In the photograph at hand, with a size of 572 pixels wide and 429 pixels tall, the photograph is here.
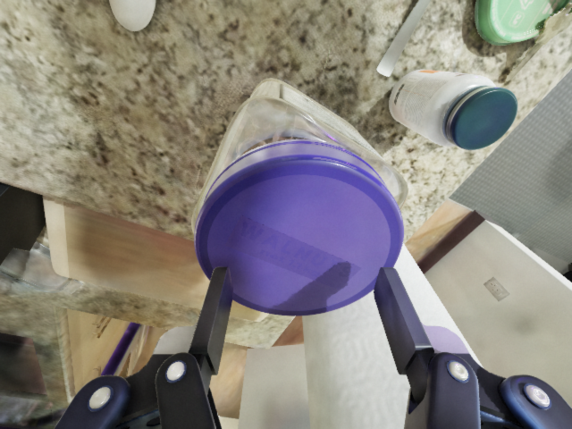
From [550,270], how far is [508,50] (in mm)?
1412

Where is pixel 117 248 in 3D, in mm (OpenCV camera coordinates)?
(-338, 67, 475)

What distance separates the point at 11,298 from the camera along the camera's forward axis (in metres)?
0.586

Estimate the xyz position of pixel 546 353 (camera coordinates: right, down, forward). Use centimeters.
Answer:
(109.6, 58.5, 99.7)

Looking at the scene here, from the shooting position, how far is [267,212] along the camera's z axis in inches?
4.48

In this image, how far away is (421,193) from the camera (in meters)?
0.308

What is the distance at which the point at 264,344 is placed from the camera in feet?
2.368

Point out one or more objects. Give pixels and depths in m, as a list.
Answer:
- metal spoon (419,10): 0.200 m

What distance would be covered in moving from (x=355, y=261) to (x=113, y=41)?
281 millimetres

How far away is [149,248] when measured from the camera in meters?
0.477

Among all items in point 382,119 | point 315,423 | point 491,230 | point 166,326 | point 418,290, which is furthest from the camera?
point 491,230

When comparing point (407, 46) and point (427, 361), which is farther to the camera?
point (407, 46)

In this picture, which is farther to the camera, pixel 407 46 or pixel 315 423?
pixel 407 46

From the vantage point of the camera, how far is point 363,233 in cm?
12.2

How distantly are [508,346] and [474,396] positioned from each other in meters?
1.558

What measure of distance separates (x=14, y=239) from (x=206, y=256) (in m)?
0.489

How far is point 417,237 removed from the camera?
1610 millimetres

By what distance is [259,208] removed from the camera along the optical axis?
113 millimetres
